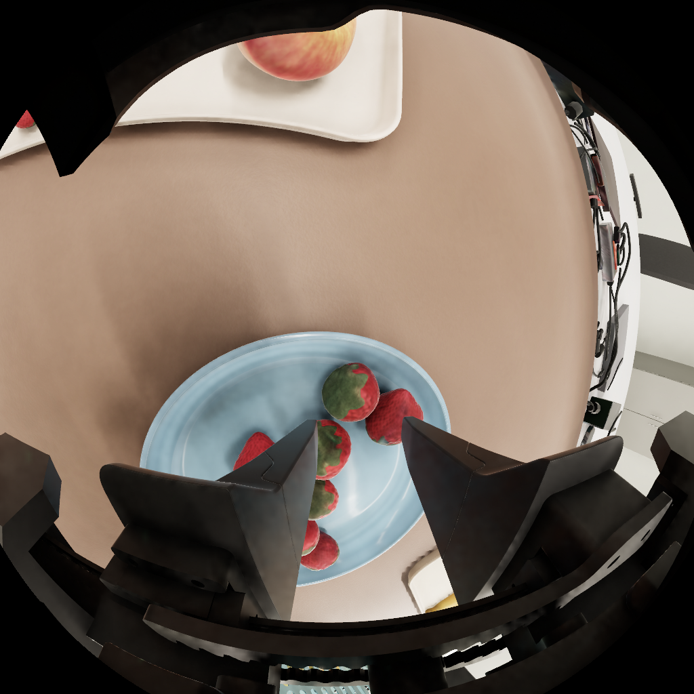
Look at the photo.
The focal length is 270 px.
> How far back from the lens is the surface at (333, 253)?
14.8 centimetres
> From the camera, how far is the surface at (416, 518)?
18.2 centimetres
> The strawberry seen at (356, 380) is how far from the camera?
13.6 centimetres
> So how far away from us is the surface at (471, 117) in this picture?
16.5 centimetres
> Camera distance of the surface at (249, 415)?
14.3 centimetres
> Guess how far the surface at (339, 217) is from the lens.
14.5 centimetres
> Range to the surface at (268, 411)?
14.6 centimetres
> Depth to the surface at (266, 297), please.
13.9 centimetres
